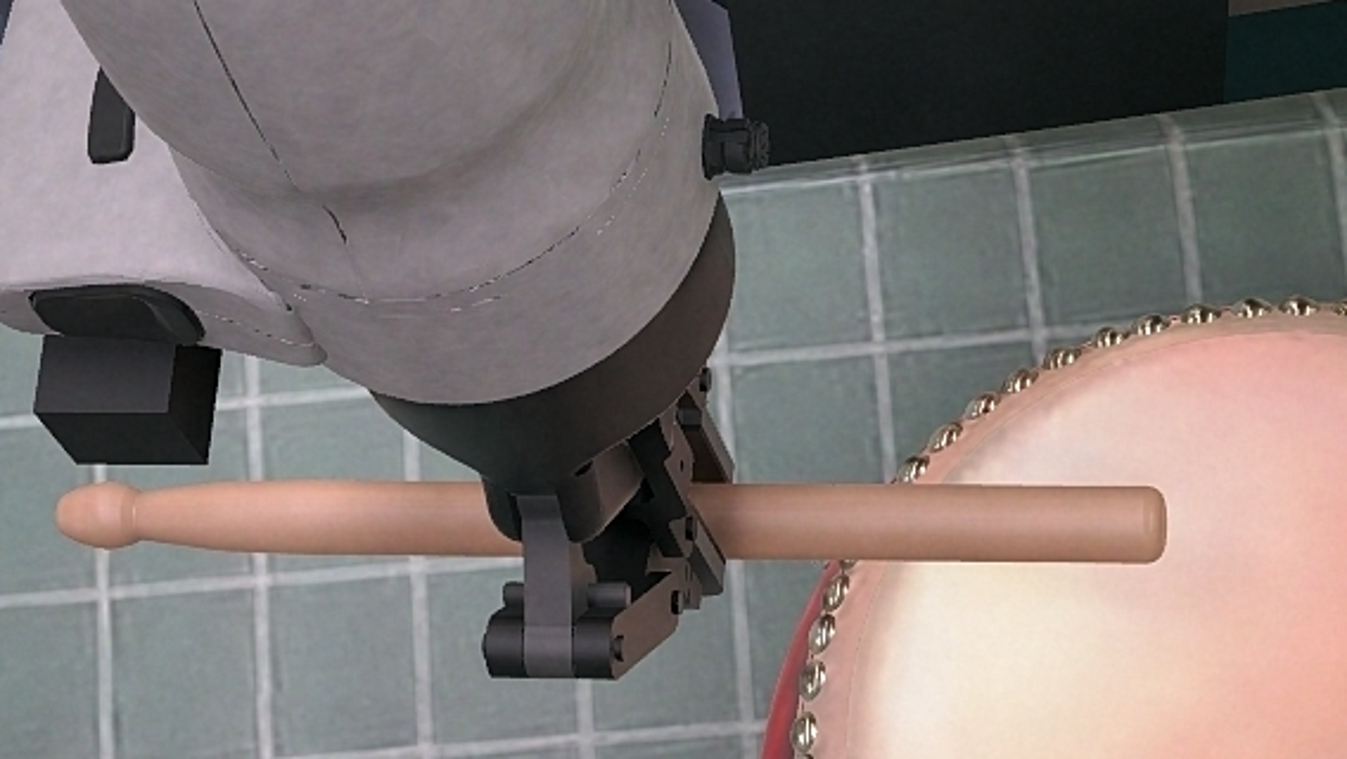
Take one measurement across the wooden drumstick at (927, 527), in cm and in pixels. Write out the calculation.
True size ≈ 1.6 cm
Opposite edges: (927, 562), (928, 484)
Apparent size = sqrt((928 - 927)^2 + (562 - 484)^2) = 78 px
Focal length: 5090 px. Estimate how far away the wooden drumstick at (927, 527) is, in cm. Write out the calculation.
Depth = focal length * true size / apparent size = 5090 * 1.6 / 78 = 104.4 cm
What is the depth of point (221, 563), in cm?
125.9
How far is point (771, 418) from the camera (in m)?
1.259
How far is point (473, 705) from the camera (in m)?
1.238
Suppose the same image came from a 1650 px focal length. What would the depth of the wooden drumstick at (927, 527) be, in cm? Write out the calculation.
Depth = focal length * true size / apparent size = 1650 * 1.6 / 78 = 33.8 cm
